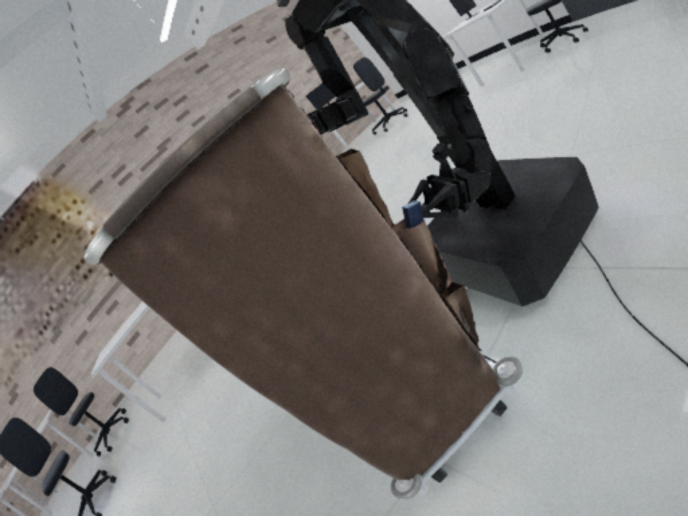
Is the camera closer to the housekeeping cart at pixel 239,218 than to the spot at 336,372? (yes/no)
yes
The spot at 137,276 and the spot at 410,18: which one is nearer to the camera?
the spot at 137,276
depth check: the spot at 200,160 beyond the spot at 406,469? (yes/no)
no
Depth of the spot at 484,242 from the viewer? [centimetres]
approximately 120.5 centimeters
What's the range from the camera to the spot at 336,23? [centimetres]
approximately 103.8 centimeters
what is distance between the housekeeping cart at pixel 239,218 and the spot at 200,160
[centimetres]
approximately 10.1 centimeters
